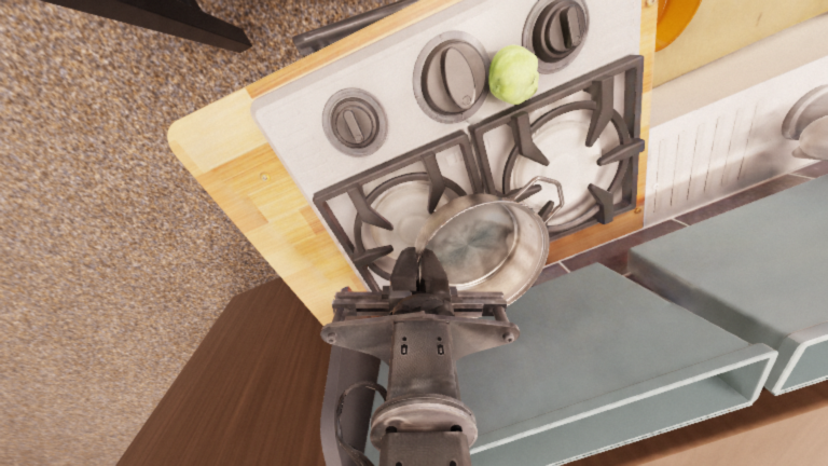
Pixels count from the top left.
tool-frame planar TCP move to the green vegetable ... right by 2.3 inches; up by 4.8 inches
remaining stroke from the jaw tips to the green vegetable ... 1.6 inches
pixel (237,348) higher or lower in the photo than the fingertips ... lower
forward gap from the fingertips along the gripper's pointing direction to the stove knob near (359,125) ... 1.7 inches
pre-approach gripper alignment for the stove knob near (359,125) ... left by 1.6 inches; up by 3.4 inches
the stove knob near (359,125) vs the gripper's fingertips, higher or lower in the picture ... higher
